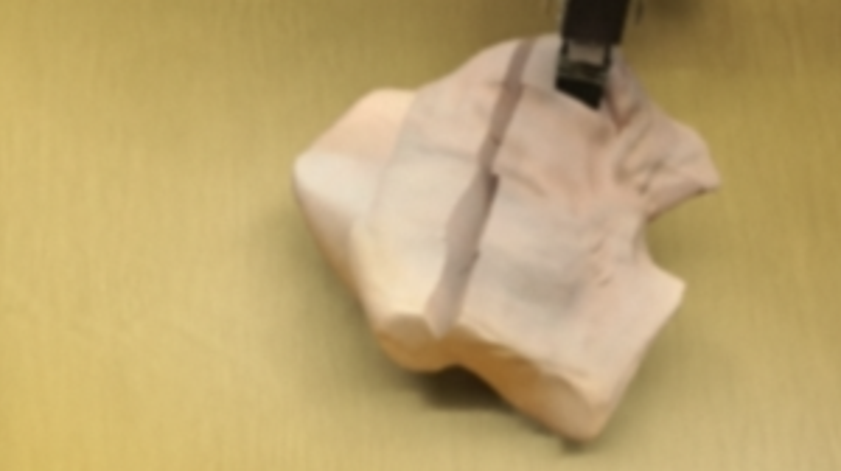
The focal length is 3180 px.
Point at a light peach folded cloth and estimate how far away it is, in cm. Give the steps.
Pixel: (413, 220)
Endpoints: (393, 89), (644, 350)
Span in the image = √((644 - 393)² + (350 - 89)²) = 362 px
Real span ≈ 17.1 cm
Depth = focal length × real span / span in the image = 3180 × 17.1 / 362 = 150.2 cm
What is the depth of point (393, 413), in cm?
145.4
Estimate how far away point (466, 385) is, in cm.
146.6
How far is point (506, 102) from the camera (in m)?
1.446
